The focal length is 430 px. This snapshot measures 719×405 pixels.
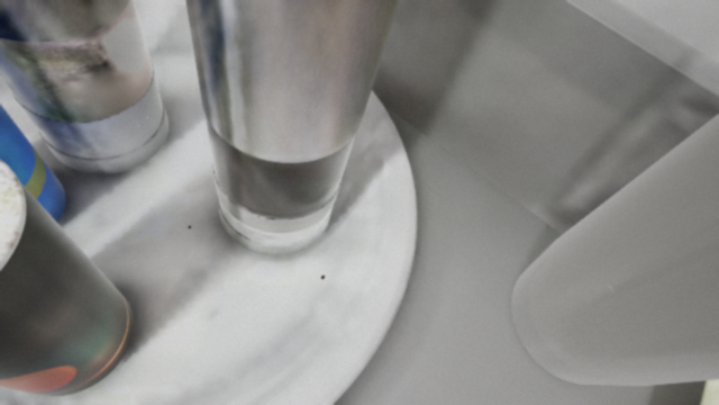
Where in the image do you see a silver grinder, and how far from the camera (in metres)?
(287, 221), 0.155 metres

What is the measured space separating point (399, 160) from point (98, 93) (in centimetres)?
12.3

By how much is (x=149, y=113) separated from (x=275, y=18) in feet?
0.387

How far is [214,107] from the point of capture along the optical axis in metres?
0.113

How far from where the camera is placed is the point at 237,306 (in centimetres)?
17.0

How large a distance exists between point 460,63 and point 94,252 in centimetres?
17.3

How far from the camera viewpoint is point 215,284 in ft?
0.564

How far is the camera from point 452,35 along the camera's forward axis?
0.186 m

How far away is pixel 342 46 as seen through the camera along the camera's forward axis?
0.293 feet

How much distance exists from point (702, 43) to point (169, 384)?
22.4 cm

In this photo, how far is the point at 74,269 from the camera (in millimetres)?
106

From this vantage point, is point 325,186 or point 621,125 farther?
point 621,125

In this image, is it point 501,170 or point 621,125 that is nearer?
point 621,125

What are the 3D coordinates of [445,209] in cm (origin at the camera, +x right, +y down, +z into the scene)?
(4.3, 0.4, 21.6)

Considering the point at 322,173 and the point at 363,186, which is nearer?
the point at 322,173

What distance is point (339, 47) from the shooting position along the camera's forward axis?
8.9 centimetres

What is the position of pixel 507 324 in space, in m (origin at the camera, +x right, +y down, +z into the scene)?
(0.067, 0.055, 0.193)

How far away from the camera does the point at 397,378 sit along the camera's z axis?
172 mm
